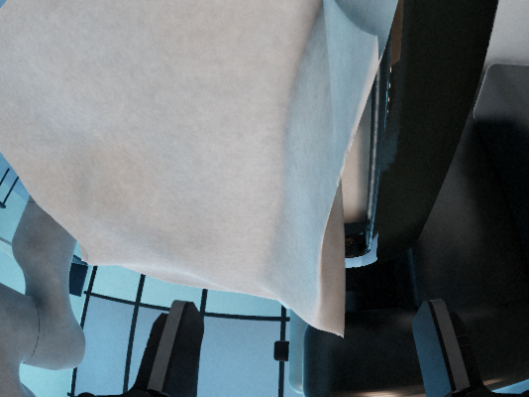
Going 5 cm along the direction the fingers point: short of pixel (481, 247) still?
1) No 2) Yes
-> 2) Yes
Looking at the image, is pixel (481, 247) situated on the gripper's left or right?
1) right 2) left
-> 1) right
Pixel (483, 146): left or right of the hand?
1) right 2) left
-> 1) right
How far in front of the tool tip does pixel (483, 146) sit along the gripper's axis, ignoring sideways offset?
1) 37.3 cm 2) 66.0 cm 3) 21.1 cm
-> 3) 21.1 cm
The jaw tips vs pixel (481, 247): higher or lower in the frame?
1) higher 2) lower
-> 2) lower
